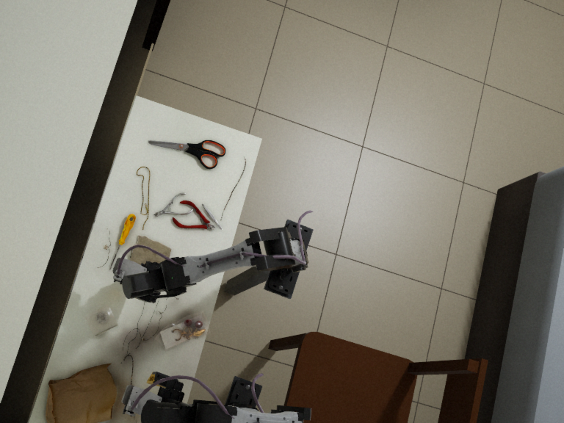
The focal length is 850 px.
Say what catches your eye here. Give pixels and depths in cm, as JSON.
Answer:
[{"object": "yellow handled screwdriver", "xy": [129, 225], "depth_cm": 226.2}, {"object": "brown paper bag", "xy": [81, 393], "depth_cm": 212.9}, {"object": "clear packet", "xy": [186, 328], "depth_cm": 224.6}, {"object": "clear bag", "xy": [106, 318], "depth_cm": 220.7}, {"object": "red handled pliers", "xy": [193, 205], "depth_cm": 233.1}]

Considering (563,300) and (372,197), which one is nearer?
(563,300)

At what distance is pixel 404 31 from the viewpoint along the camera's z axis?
3.495 meters

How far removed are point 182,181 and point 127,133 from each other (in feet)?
0.654

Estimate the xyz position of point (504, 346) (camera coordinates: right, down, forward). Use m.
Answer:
(0.793, 0.481, 3.024)

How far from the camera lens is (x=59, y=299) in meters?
2.908

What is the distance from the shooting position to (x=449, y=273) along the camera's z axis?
131.31 inches

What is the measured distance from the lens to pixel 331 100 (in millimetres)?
3342

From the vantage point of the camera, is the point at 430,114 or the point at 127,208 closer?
the point at 127,208

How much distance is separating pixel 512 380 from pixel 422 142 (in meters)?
1.030

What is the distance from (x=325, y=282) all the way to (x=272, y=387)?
1.441ft

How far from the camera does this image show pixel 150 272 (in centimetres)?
201.6

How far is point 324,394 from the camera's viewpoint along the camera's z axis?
2.626 meters

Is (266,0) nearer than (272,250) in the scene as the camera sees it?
No

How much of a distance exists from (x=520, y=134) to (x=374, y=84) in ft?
2.197

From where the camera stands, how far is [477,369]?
2348mm

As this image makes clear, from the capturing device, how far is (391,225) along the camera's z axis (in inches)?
130.21

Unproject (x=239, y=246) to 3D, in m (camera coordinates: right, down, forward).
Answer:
(-0.097, 0.080, 1.937)
